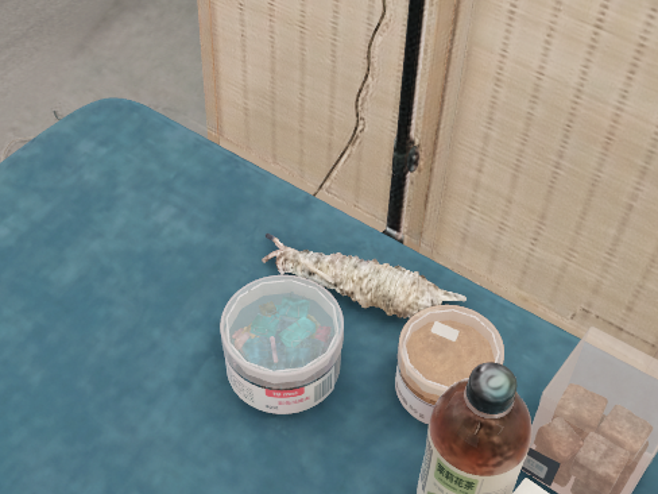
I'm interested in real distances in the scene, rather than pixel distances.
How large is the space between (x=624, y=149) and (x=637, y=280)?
9.58 inches

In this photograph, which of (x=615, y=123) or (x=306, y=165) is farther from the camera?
(x=306, y=165)

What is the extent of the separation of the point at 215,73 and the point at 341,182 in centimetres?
31.5

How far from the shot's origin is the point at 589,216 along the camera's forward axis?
140.1cm

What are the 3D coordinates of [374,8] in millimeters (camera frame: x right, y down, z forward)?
(69, -364, 1403)

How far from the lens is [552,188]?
141.5 cm

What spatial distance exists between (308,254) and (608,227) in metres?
0.709

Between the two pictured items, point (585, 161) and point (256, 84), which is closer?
point (585, 161)

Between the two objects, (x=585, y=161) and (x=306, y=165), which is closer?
(x=585, y=161)

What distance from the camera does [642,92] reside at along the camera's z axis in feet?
3.953

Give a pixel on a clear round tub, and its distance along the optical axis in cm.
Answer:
(281, 404), 74.8 cm

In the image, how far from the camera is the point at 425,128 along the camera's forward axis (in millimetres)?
1507

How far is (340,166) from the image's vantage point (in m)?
1.697

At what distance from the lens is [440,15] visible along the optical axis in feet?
4.389

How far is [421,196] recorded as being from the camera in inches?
63.91

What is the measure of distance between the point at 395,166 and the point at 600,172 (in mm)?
313

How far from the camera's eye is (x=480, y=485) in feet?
1.936

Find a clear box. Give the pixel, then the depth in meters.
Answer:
[612,483], 0.663 meters

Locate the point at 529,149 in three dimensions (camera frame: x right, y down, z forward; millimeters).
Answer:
(305, -149, 1395)
